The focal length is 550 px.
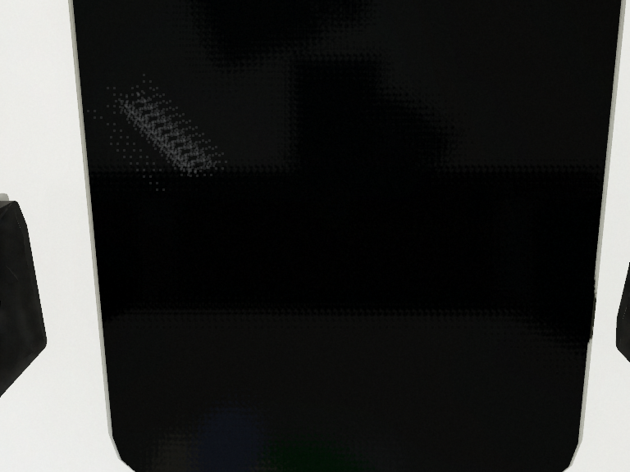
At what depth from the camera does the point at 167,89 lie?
0.075 metres

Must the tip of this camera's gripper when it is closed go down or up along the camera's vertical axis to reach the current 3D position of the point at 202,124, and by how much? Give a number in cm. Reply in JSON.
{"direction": "up", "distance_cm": 2.1}

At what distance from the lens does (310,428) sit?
8.5cm

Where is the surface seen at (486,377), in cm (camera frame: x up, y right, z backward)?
(-2.1, 2.6, -8.2)

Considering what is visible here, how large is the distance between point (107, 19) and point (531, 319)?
0.073 m

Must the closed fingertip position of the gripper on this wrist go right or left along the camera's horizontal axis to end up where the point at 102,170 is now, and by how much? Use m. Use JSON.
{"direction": "left", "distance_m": 0.032}

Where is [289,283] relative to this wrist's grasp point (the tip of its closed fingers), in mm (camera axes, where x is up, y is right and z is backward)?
(-1, -6, 1)

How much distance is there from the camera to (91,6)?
0.240 ft

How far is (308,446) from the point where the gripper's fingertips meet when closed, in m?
0.028

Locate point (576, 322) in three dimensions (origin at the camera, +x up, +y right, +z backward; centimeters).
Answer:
(-1.3, 3.8, -8.0)

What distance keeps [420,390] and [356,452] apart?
1.4 cm

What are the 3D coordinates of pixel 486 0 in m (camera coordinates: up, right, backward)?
(0.031, 0.022, -0.071)

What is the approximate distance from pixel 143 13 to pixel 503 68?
49 millimetres

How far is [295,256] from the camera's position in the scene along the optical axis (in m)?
0.079

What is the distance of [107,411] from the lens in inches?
3.41

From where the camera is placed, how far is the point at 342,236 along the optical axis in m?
0.078

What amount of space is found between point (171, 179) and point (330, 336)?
1.28 inches

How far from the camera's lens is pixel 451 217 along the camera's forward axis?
3.04 inches

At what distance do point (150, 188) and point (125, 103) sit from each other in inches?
0.48

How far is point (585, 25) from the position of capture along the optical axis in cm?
7.1

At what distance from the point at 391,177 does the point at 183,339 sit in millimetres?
39

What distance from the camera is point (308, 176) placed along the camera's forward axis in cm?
7.7
